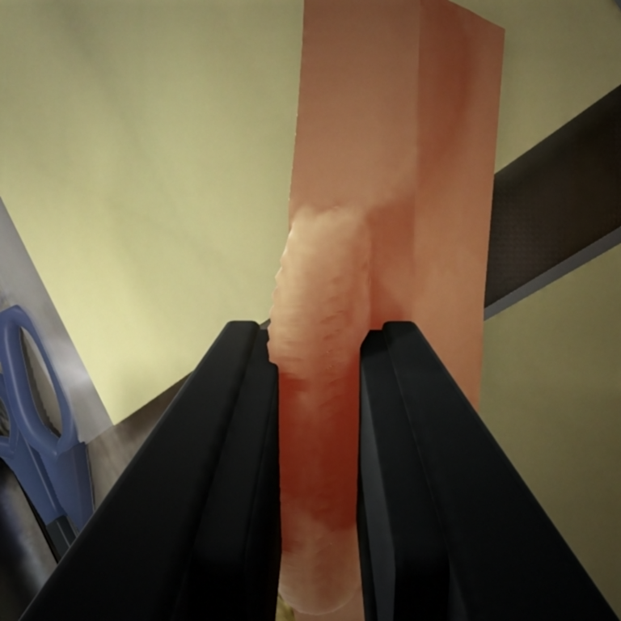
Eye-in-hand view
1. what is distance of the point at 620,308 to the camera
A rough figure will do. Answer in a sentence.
From the viewpoint of this photo, the point at 620,308 is 12 centimetres away.
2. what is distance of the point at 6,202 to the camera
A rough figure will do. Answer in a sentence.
From the viewpoint of this photo, the point at 6,202 is 25 centimetres away.
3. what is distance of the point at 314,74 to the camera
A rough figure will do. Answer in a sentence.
From the viewpoint of this photo, the point at 314,74 is 7 centimetres away.
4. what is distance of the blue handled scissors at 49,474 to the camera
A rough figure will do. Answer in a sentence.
From the viewpoint of this photo, the blue handled scissors at 49,474 is 27 centimetres away.
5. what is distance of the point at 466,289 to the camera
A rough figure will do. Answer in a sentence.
From the viewpoint of this photo, the point at 466,289 is 10 centimetres away.
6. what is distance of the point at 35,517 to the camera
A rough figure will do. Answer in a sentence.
From the viewpoint of this photo, the point at 35,517 is 31 centimetres away.
